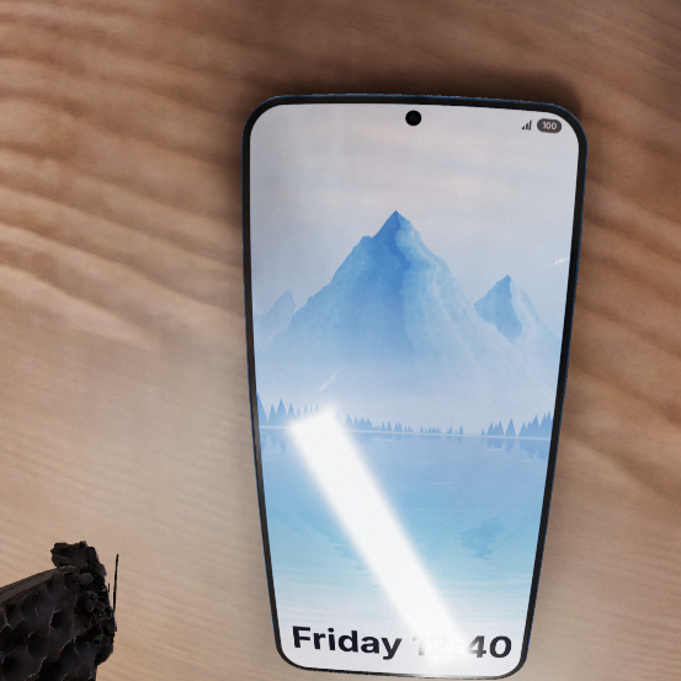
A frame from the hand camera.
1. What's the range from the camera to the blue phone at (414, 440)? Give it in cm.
Approximately 15.2 cm.
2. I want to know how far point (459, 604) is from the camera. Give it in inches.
Estimated at 6.4 in.
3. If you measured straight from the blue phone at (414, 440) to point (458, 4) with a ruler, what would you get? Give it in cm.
Roughly 10.2 cm in a straight line.
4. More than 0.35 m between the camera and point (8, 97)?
No.
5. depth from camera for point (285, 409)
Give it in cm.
15.5 cm from the camera.
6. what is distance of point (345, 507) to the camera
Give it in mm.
It's about 160 mm away.
